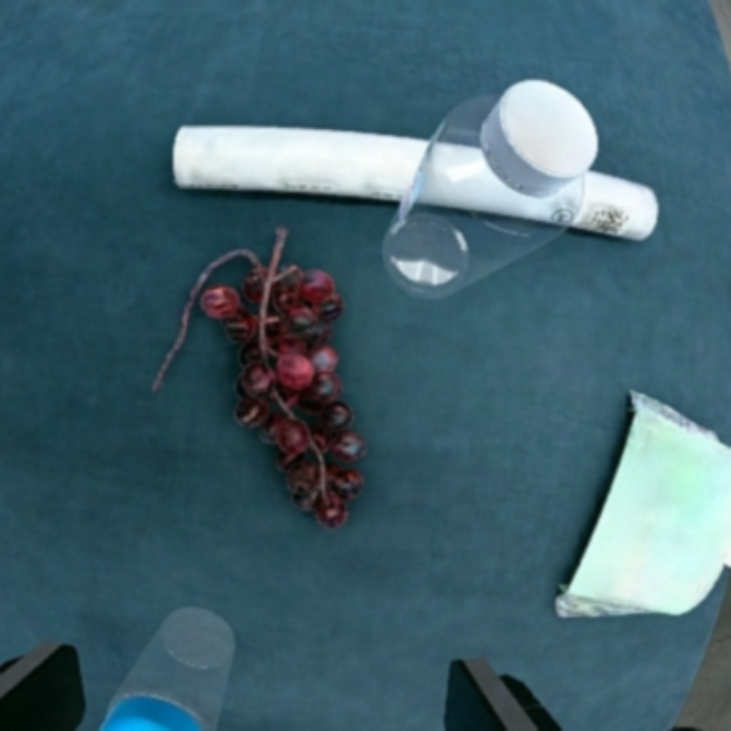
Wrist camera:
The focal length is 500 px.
What translation, sideways and vertical only, points the jaws at the long white tube at pixel (309, 155)?
Answer: 11 mm to the right, 206 mm up.
What translation, sideways and vertical only, points the jaws at the point at (103, 246)?
Answer: 122 mm to the left, 170 mm up.
What translation, sideways and vertical only, points the jaws at the point at (596, 459)?
Answer: 203 mm to the right, 31 mm up.
How far ahead of the fingertips is the blue capped container at pixel (176, 674), measured along the gripper's pointing direction?
Answer: 115 mm.
